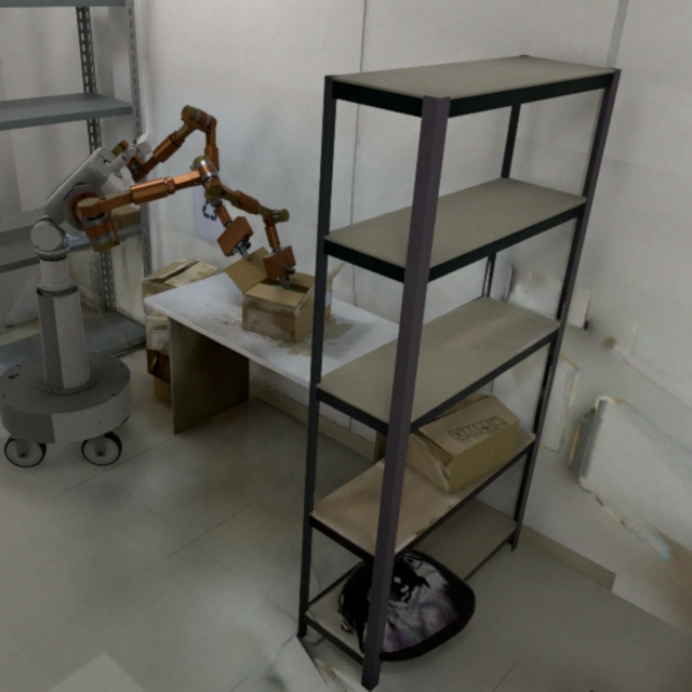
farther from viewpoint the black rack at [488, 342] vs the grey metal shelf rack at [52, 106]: The grey metal shelf rack.
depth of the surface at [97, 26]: 378 cm.
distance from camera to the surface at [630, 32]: 217 cm.
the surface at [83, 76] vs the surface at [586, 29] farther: The surface at [83, 76].
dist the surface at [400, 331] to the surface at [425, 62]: 126 cm.
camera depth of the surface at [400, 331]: 182 cm.
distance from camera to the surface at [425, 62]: 263 cm.
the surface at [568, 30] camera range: 228 cm.
